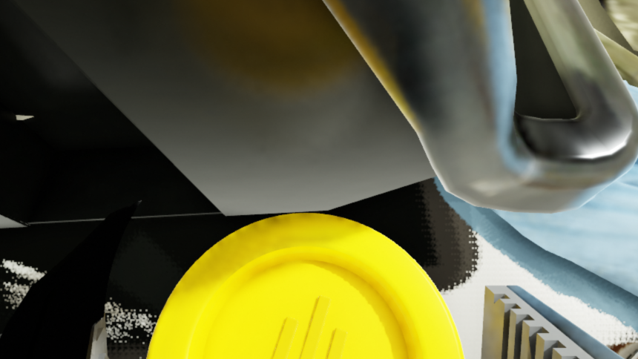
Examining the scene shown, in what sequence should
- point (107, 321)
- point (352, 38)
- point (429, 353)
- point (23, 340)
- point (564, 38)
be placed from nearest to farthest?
point (23, 340) → point (352, 38) → point (429, 353) → point (564, 38) → point (107, 321)

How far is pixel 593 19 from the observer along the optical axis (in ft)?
0.633

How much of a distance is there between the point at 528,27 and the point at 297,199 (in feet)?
0.271

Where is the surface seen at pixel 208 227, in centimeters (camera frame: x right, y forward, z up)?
(-4.0, 14.0, -1.7)

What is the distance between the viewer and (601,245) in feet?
0.391

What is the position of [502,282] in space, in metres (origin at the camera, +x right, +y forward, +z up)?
(0.061, 0.133, -0.034)

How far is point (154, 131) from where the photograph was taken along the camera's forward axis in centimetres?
7.8

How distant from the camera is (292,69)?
61 millimetres

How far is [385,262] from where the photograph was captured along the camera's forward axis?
7.3cm

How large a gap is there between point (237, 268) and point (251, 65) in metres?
0.036

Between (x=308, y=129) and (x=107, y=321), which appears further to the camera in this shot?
(x=107, y=321)

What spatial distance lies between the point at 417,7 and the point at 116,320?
0.432ft

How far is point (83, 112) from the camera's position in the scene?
125 mm

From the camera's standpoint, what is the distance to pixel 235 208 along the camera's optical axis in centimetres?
13.3

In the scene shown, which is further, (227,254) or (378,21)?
(227,254)

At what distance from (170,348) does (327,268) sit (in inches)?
1.20

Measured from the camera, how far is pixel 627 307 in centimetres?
13.0

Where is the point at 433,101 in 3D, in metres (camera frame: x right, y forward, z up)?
(0.013, 0.046, 0.009)

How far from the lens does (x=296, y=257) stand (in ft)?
0.252

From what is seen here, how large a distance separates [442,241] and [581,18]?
0.078 meters

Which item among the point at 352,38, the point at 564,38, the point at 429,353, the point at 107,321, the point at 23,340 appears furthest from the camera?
the point at 107,321

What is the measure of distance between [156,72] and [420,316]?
2.32 inches

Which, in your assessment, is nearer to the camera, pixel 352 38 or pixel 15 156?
pixel 352 38
